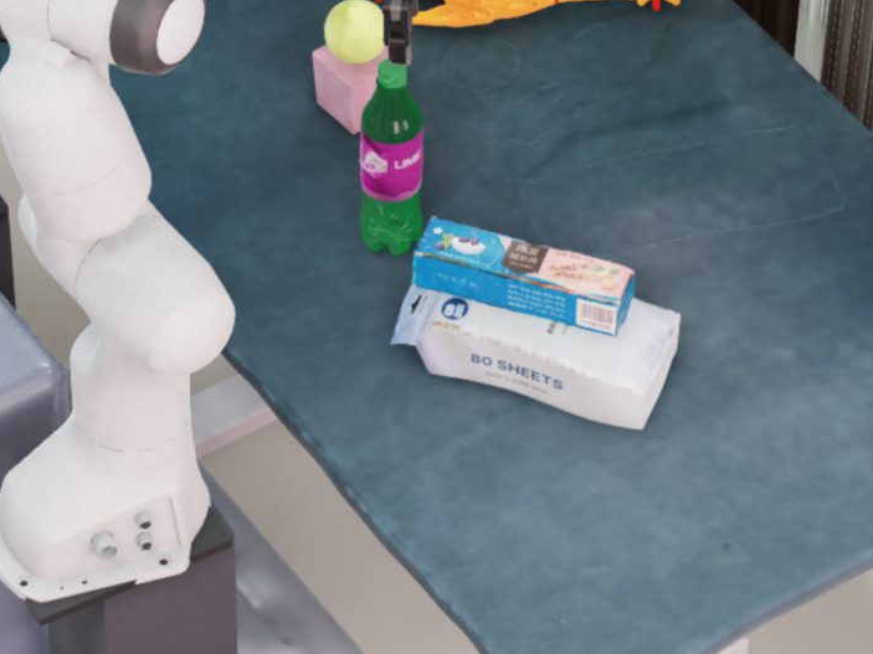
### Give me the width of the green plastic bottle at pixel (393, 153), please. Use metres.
0.06 metres

